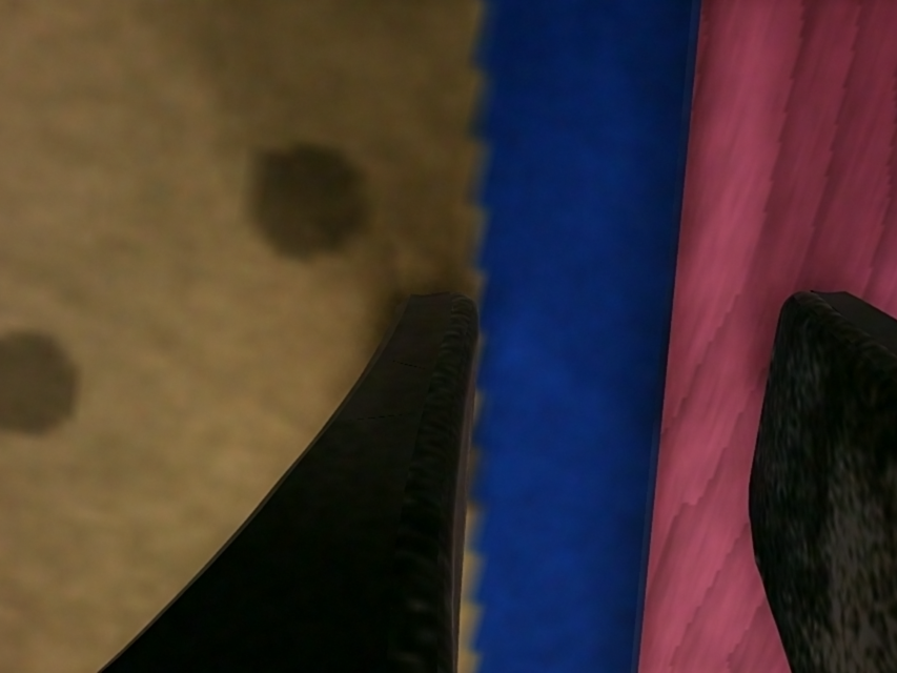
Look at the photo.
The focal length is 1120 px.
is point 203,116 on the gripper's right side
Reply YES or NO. NO
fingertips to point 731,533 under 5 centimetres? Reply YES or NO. YES
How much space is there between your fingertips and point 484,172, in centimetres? 1.8
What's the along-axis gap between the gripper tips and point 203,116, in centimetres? 0.5
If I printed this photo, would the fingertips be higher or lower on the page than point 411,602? higher
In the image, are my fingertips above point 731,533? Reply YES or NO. YES
